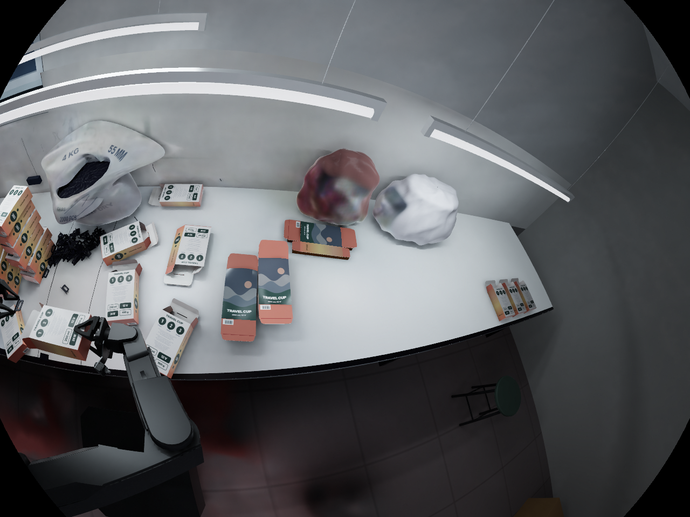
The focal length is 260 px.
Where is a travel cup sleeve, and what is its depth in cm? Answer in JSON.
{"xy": [269, 308], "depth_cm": 85.5}
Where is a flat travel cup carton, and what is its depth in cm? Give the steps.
Position in the image: (311, 242)
Endpoints: (283, 235), (356, 245)
Apparent size = sqrt((356 - 283)**2 + (245 - 235)**2) = 74 px
True size ~ 33.2 cm
Depth = focal length * true size / apparent size = 260 * 33.2 / 74 = 116.6 cm
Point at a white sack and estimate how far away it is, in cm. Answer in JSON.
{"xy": [413, 196], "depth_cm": 116.4}
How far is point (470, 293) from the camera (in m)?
1.331
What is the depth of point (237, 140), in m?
0.957
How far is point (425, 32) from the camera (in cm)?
68.8
